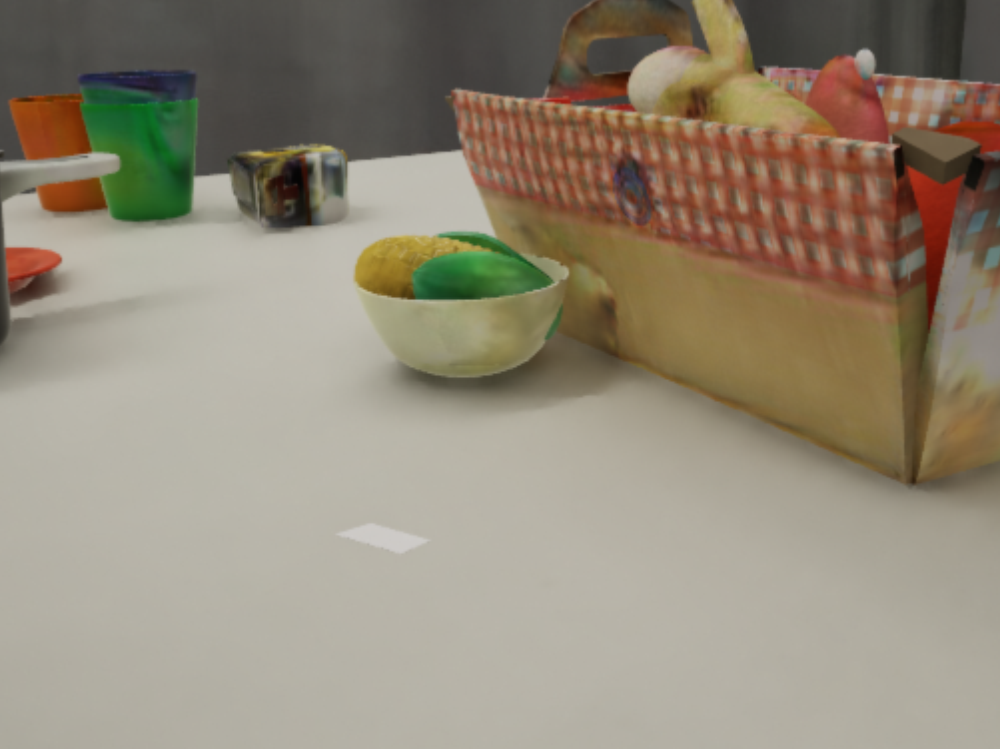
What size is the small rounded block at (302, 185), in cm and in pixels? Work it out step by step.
Physical size ≈ 8.1 cm
Edge pixels: (233, 189), (347, 184)
Apparent size = √((347 − 233)² + (189 − 184)²) = 114 px
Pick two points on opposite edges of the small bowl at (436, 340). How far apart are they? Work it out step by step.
Physical size ≈ 6.9 cm
Edge pixels: (377, 334), (560, 305)
Apparent size = √((560 − 377)² + (334 − 305)²) = 185 px
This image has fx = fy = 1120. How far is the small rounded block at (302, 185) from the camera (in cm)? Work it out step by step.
Distance from the camera = focal length × physical size / apparent size = 1120 × 8.1 / 114 = 79.6 cm
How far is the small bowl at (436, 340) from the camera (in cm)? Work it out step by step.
Distance from the camera = focal length × physical size / apparent size = 1120 × 6.9 / 185 = 41.8 cm
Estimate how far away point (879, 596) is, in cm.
26.5
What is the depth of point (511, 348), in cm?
41.1
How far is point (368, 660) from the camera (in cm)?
24.3
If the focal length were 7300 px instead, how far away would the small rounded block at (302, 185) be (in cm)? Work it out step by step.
Distance from the camera = focal length × physical size / apparent size = 7300 × 8.1 / 114 = 518.7 cm
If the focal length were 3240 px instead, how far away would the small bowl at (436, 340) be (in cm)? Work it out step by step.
Distance from the camera = focal length × physical size / apparent size = 3240 × 6.9 / 185 = 120.8 cm
